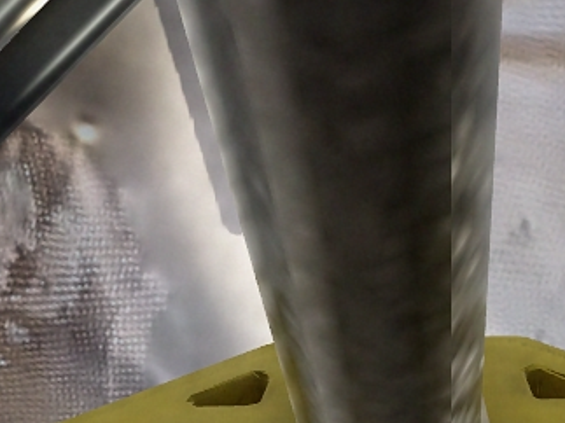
Measured point to point, the surface at 539,284 and the surface at 550,44 are 7.1 cm apart.
The straight-line distance between the surface at 312,154 and the surface at 182,263 is 31.8 cm.
From the viewpoint of this photo, the surface at 550,44 is 32.6 cm away.
Between the surface at 312,154 and the surface at 125,338, the object deeper in the scene is the surface at 125,338.
The surface at 182,263 sits 35.7 cm from the camera.
From the viewpoint of this photo, the surface at 191,128 is 35.5 cm away.
Seen from the camera, the surface at 77,207 lies at a depth of 36.5 cm.
